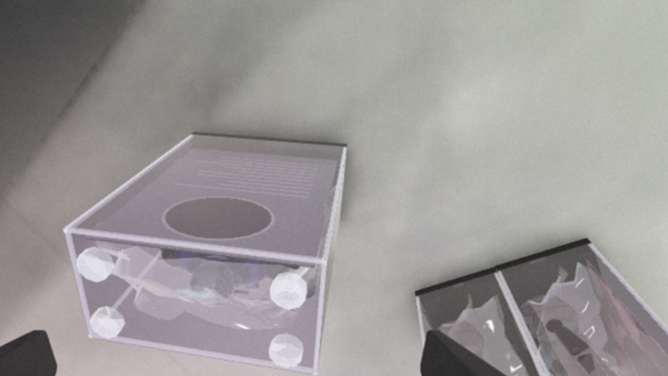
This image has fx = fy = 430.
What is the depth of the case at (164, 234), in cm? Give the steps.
Real size ≈ 8.6 cm
Edges: (72, 221), (333, 260)
Size in pixels = √((333 − 72)² + (260 − 221)²) = 264 px
Distance = focal length × real size / size in pixels = 430 × 8.6 / 264 = 14.0 cm
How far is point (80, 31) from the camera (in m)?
0.152
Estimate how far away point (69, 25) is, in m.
0.143
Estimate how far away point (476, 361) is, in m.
0.091
